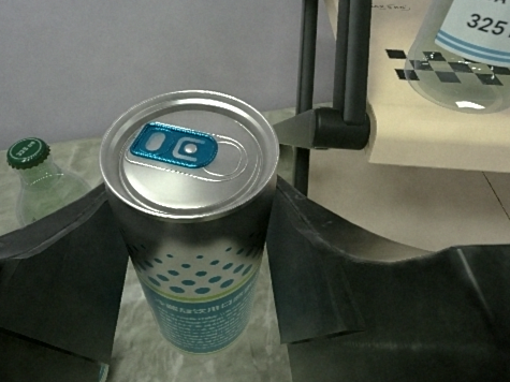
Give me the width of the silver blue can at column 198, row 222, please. 48 millimetres
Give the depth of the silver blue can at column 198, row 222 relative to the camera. 89 millimetres
